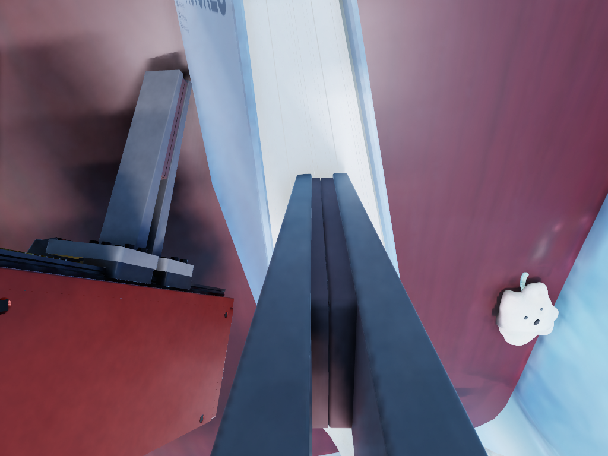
Relative to the gripper, the small white plush toy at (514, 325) is on the right.
The fingertips would draw level with the small white plush toy after a forward move of 8.4 inches.
The displacement from the fingertips to point (160, 408) in the end-effector frame is 2.9 inches to the left, 4.5 inches down and 1.7 inches forward.
Point (589, 91) is located 10.5 inches from the end effector's fingertips.
Seen from the wrist camera, the small white plush toy sits off the gripper axis vertically, at 7.4 inches down.
